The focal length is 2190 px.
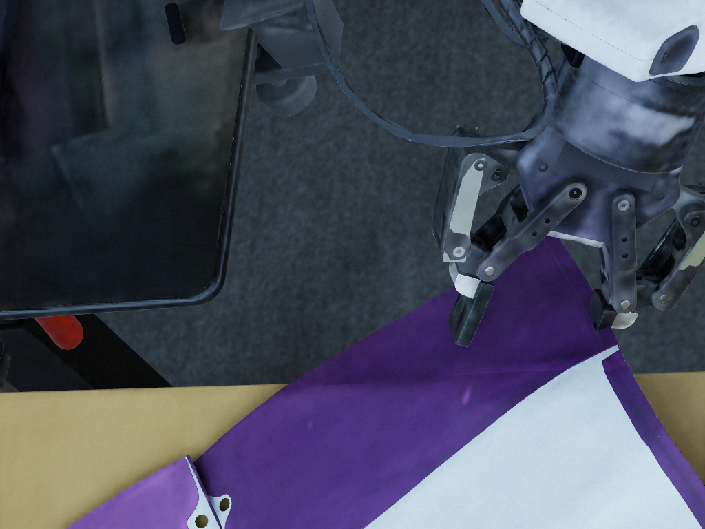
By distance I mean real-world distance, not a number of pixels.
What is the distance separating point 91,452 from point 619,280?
1.060 feet

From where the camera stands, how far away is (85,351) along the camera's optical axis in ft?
5.385

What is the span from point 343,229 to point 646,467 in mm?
1081

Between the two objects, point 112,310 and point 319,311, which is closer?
point 112,310

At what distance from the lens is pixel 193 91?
128.4 centimetres

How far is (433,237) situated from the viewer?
80.60 inches

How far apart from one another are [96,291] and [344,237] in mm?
847

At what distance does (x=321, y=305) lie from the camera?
2.060 meters

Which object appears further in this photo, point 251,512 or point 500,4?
point 251,512

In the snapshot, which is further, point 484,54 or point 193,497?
point 484,54

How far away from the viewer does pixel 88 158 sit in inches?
50.82

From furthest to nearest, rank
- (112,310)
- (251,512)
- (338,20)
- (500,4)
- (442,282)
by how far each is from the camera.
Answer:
(442,282)
(338,20)
(112,310)
(251,512)
(500,4)

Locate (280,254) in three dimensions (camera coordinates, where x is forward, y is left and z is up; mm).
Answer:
(2100, 69, 10)

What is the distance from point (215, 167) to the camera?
125.5cm

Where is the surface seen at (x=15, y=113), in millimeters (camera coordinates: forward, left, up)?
(1326, 204, 92)

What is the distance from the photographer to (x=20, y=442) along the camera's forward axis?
1224mm

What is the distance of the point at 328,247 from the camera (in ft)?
6.836

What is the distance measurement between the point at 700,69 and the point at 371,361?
0.262 metres

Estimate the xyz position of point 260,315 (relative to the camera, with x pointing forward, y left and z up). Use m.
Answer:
(2.079, 0.087, -0.049)

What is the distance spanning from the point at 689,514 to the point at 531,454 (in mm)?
84

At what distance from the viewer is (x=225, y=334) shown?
6.840 ft

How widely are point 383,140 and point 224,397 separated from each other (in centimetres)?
94.8

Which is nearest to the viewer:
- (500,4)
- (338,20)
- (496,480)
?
(500,4)
